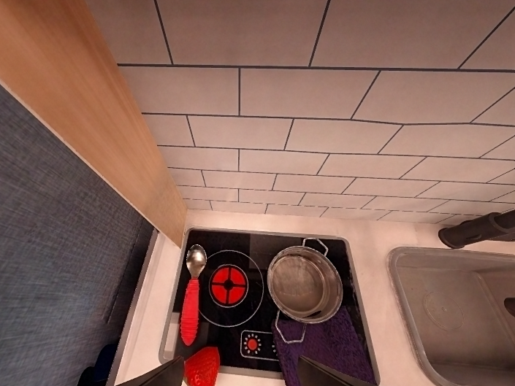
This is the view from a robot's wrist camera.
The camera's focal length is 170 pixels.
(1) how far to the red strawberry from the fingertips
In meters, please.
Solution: 0.130
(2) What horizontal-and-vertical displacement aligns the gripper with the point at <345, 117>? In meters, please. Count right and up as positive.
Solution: 0.094, 0.156
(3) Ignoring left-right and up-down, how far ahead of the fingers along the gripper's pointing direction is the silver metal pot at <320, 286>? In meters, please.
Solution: 0.151
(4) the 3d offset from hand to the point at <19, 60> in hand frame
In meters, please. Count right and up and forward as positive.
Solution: -0.099, 0.154, 0.011
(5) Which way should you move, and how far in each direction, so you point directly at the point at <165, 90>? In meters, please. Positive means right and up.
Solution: -0.061, 0.175
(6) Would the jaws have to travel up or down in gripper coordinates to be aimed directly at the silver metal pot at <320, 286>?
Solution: down
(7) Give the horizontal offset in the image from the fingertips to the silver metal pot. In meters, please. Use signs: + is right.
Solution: 0.124
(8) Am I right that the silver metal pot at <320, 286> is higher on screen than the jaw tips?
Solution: yes
